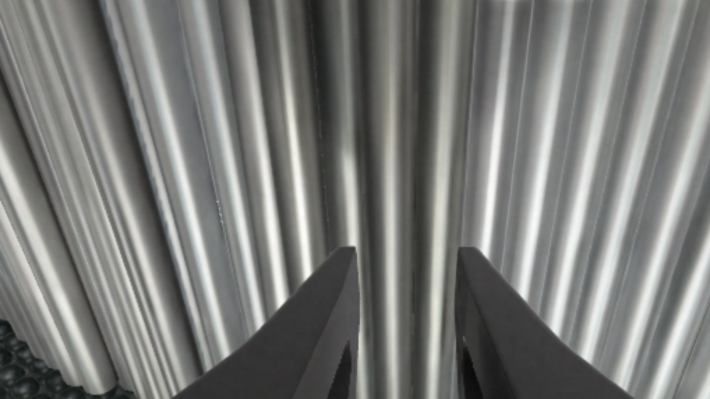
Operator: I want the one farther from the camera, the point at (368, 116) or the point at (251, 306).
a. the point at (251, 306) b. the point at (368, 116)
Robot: a
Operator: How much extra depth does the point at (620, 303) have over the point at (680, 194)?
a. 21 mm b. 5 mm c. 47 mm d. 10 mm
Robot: a
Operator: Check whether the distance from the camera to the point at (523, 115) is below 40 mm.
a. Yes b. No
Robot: b
